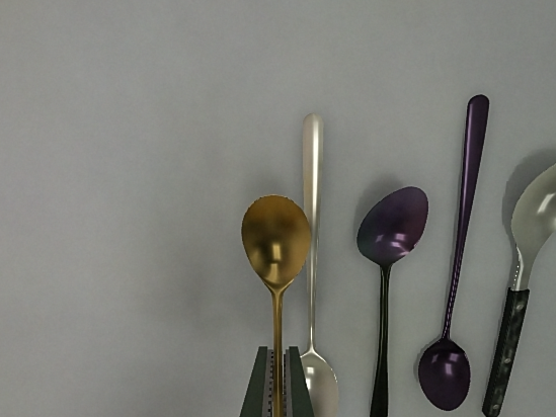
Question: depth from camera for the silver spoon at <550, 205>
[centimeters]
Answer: 19.0 cm from the camera.

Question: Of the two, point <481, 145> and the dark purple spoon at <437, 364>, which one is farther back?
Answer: The farther one is the dark purple spoon at <437, 364>.

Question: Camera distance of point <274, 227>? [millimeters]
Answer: Its depth is about 130 mm.

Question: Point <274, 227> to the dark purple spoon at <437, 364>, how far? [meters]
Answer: I'd say 0.181 m.

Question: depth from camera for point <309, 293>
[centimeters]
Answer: It's about 19.4 cm away.

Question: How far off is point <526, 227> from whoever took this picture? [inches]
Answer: 7.6 in from the camera.

